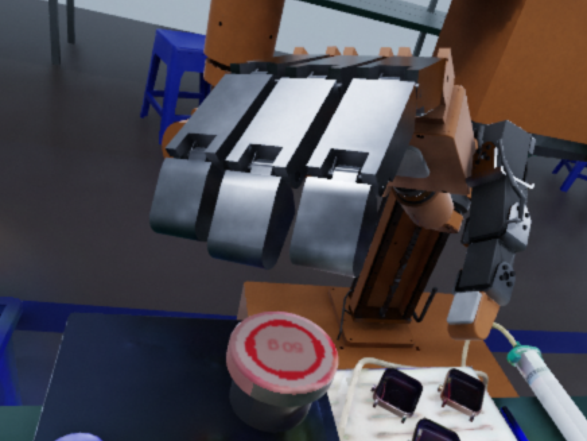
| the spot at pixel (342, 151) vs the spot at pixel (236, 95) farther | the spot at pixel (236, 95) |
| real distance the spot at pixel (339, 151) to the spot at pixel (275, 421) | 16.1 cm |
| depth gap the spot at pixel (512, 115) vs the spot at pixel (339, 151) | 35.7 cm |
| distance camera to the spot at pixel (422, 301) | 124.9 cm |
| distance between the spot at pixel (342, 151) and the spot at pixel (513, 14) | 41.8 cm |
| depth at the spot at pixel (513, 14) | 52.2 cm |
